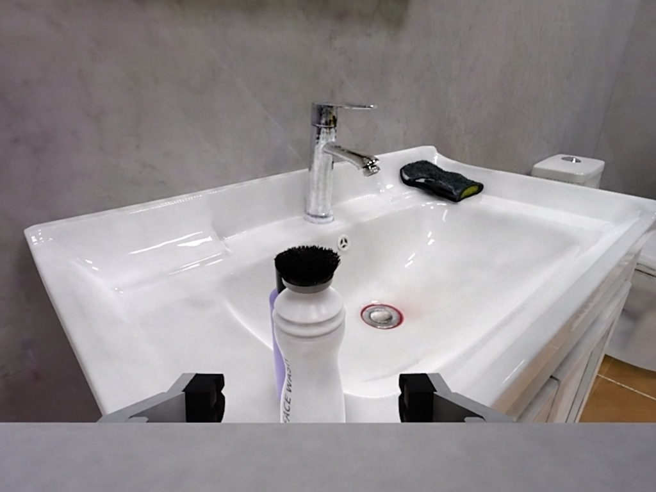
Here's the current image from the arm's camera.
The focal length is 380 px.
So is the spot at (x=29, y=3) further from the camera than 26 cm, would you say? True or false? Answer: true
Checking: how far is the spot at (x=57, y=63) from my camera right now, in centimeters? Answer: That's 42.3 cm.
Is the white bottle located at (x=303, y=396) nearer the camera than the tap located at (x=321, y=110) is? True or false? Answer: true
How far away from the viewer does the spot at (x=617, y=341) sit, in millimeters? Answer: 1425 mm.
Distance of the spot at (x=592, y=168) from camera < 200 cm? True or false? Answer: true
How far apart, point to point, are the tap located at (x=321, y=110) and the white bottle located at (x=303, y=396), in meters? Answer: It's about 0.451 m.
